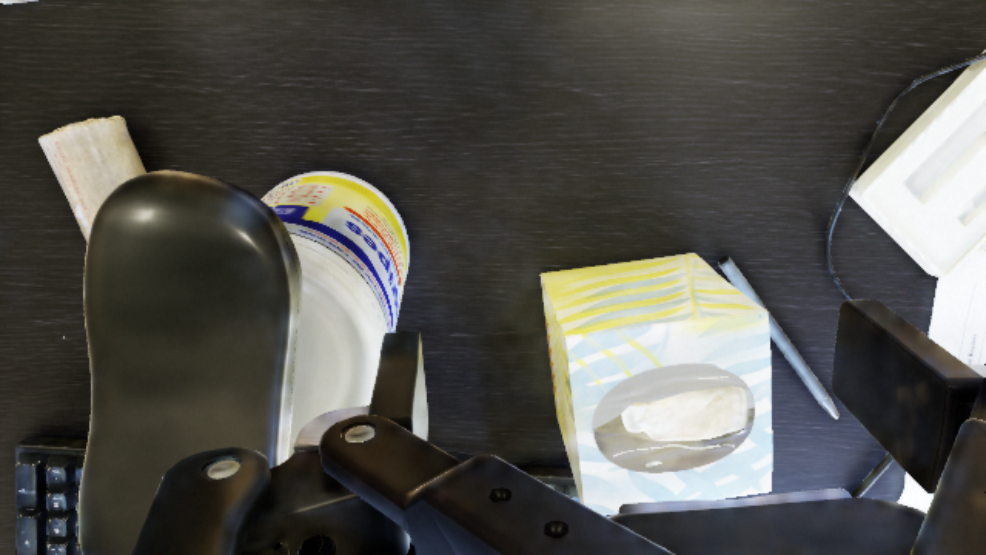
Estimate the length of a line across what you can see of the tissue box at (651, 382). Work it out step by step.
True span ≈ 13.1 cm
Edge pixels: (554, 396), (770, 367)
Apparent span = √((770 − 554)² + (396 − 367)²) = 218 px
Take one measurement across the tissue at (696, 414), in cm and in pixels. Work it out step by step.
True span ≈ 7.0 cm
Edge pixels: (624, 426), (747, 407)
Apparent span = √((747 − 624)² + (426 − 407)²) = 124 px
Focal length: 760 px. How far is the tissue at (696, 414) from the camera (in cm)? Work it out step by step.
Depth = focal length × true span / apparent span = 760 × 7.0 / 124 = 42.9 cm
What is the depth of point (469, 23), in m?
0.48
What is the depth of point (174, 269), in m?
0.26
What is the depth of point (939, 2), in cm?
49.7
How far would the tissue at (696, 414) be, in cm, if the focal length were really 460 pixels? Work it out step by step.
Depth = focal length × true span / apparent span = 460 × 7.0 / 124 = 26.0 cm
